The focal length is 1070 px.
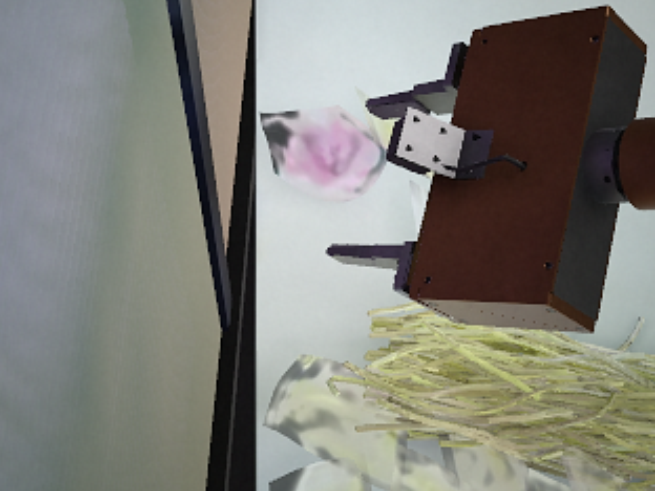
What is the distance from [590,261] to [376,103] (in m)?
0.180

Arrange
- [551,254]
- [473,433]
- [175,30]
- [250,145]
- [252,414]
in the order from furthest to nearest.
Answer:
[250,145] > [252,414] > [175,30] > [473,433] > [551,254]

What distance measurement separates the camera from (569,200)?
49.6cm

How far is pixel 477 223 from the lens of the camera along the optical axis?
20.76 inches

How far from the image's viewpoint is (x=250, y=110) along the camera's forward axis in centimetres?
184.0

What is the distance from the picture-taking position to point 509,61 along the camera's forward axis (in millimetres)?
552

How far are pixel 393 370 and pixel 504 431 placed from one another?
0.319ft

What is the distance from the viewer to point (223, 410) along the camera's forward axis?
1592 millimetres

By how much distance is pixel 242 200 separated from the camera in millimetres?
1757

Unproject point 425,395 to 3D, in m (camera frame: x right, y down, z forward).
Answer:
(0.075, 0.115, 0.821)

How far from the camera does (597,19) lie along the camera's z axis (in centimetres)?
52.3

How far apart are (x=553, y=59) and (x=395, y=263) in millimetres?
135

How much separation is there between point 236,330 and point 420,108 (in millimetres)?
1077

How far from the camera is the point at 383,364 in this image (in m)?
0.833

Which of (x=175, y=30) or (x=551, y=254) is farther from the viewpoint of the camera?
(x=175, y=30)

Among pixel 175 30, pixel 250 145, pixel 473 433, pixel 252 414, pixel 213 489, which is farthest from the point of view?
pixel 250 145

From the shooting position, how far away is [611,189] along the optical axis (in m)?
0.498

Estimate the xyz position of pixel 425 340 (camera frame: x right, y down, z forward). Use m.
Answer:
(0.077, 0.075, 0.848)

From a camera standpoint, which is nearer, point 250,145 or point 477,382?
point 477,382

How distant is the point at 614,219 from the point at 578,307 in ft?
0.176

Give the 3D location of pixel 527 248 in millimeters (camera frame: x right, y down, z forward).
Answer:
(94, 1, 501)

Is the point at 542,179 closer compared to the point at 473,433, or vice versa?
the point at 542,179

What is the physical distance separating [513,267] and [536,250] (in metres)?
0.014
